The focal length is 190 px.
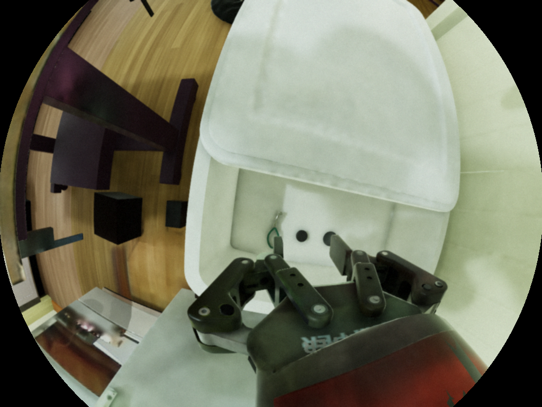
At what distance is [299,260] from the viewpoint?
343 millimetres

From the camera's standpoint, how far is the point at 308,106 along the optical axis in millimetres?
194

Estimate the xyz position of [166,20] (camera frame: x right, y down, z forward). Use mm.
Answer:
(-703, -1226, 687)

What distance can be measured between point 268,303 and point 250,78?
0.904ft

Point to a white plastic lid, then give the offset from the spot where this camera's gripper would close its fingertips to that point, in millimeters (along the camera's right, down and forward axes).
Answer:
[400, 131], offset (145, -136, 33)

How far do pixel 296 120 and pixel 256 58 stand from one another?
0.316 feet

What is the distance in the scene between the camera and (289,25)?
7.36 inches

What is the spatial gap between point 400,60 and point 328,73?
0.533 ft

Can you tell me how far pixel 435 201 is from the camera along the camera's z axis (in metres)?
0.200

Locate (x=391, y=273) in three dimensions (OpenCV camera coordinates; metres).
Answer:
(0.086, 0.050, 0.109)

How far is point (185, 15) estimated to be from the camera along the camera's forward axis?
693mm

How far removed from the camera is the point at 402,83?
0.645ft

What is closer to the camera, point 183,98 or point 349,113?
point 349,113

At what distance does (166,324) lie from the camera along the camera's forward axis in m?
0.492

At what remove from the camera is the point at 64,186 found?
69.4 cm

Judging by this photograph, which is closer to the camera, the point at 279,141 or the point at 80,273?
the point at 279,141

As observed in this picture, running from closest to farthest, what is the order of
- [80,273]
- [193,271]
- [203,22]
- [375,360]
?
[375,360]
[193,271]
[203,22]
[80,273]

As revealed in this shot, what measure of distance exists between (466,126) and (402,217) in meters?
0.295
